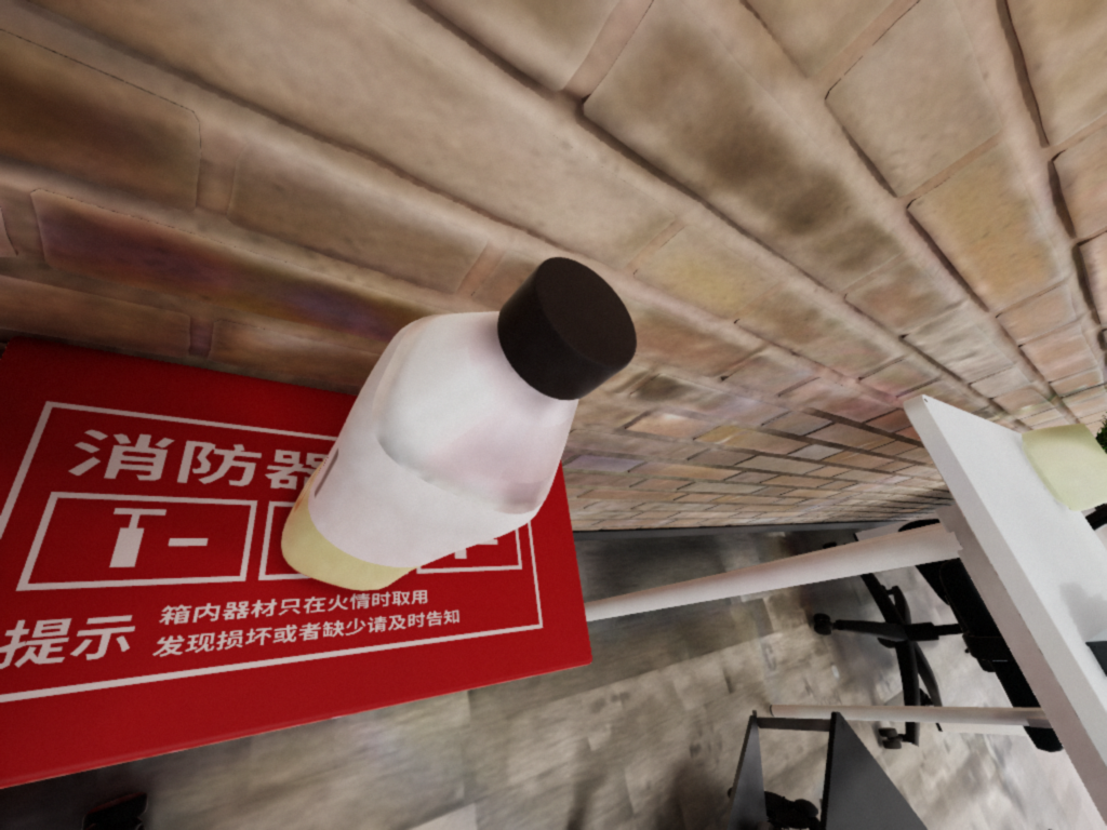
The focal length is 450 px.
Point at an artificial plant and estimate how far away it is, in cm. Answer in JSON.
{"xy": [1074, 468], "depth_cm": 65.3}
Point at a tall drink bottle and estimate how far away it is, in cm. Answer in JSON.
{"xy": [468, 459], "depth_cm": 14.0}
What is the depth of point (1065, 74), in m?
0.206
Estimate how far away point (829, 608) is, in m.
1.631
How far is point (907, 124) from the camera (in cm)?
21.5
